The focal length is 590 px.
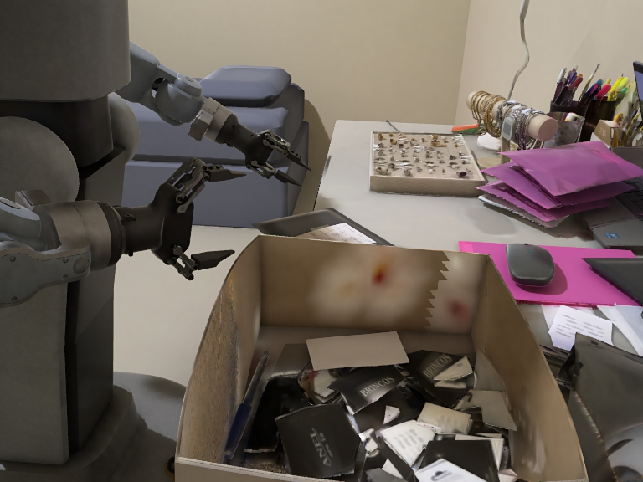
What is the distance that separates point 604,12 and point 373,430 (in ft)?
4.496

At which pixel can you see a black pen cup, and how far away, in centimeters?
(563, 103), 126.3 centimeters

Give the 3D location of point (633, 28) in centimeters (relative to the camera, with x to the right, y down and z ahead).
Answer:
(68.3, -46.4, 129.4)

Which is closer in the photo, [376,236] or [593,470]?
[593,470]

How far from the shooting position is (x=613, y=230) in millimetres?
851

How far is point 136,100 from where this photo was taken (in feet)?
3.886

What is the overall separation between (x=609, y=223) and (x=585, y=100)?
0.483 m

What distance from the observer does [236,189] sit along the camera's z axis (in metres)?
2.580

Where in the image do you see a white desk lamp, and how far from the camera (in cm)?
(522, 12), 116.1 cm

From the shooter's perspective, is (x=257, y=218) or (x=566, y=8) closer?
(x=566, y=8)

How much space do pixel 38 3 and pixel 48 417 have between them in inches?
23.98

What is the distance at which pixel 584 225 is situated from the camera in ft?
2.895

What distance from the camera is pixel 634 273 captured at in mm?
720

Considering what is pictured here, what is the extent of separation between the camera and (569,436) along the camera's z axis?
1.161ft

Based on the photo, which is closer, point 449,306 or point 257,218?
point 449,306

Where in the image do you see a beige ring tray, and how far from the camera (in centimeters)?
[437,178], 99.1 centimeters

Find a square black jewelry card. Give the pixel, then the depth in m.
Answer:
(307, 446), 0.447 m

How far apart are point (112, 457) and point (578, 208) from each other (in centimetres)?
87.2

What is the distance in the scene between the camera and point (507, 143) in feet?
3.590

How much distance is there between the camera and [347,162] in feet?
3.776

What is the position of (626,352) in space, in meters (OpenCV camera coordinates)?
(0.286, 0.105, 0.554)
